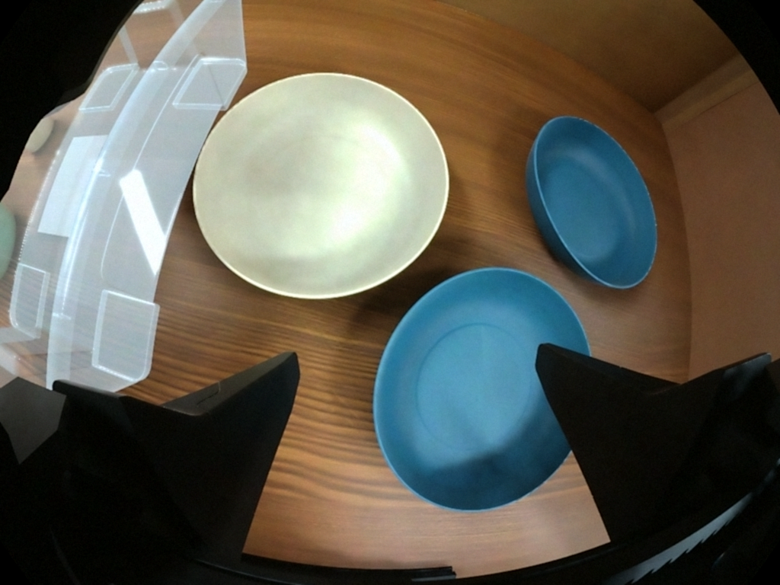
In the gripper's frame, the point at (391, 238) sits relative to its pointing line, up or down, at 1 inch up.
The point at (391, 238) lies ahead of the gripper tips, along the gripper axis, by 7 inches.
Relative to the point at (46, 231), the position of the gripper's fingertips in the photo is lower.
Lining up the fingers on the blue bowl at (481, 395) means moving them 3 inches right and 4 inches down.
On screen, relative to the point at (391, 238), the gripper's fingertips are lower.
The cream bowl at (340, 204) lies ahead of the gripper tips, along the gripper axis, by 7 inches.
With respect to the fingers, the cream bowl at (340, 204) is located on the left.
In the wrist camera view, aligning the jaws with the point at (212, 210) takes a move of 6 inches left and 2 inches up.
